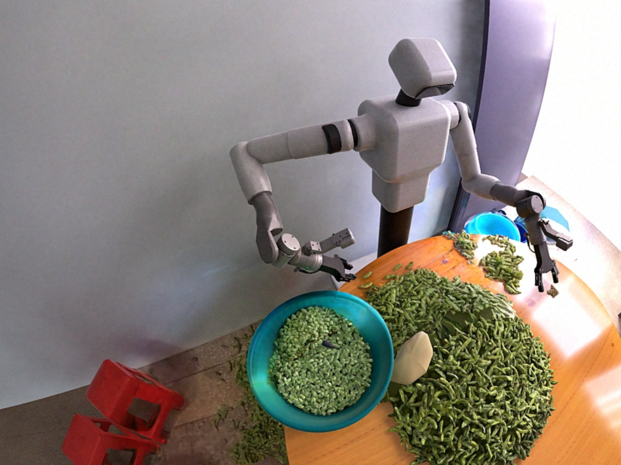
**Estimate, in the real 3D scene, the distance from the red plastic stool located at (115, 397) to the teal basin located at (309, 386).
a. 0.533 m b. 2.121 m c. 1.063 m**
c. 1.063 m

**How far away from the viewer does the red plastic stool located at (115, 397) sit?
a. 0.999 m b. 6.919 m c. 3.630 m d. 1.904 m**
a. 0.999 m

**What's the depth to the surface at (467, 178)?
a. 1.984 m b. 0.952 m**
b. 0.952 m

